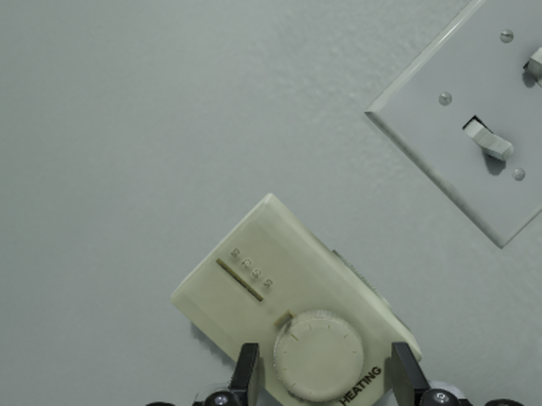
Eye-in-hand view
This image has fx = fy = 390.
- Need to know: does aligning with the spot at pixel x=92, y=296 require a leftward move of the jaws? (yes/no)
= Yes
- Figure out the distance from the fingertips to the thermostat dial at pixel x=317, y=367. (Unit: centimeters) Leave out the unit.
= 1.1
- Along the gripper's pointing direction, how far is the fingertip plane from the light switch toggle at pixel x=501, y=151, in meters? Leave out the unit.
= 0.038
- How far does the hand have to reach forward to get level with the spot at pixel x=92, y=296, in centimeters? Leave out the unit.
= 5.4
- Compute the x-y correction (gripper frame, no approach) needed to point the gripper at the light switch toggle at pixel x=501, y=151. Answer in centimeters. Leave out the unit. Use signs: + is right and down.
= [9.4, -9.3]
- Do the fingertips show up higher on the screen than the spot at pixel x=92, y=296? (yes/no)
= No
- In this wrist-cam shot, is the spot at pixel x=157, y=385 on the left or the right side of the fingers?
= left
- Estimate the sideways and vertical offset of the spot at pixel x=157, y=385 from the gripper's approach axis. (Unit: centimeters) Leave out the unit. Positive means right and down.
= [-10.0, 4.9]
